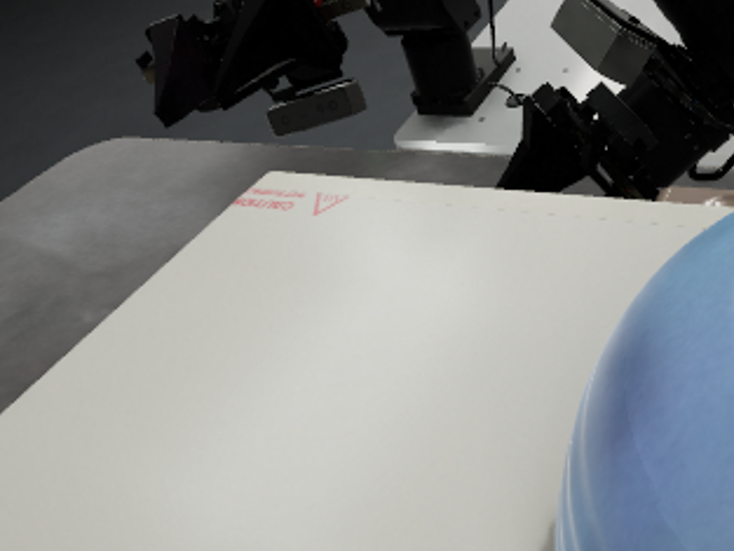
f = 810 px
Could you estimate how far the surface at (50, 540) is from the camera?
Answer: 192 mm.
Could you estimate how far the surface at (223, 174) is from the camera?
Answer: 788 mm.
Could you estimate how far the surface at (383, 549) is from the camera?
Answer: 161 mm.
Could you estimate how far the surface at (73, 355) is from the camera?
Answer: 246 mm.
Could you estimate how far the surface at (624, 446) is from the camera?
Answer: 109 mm.
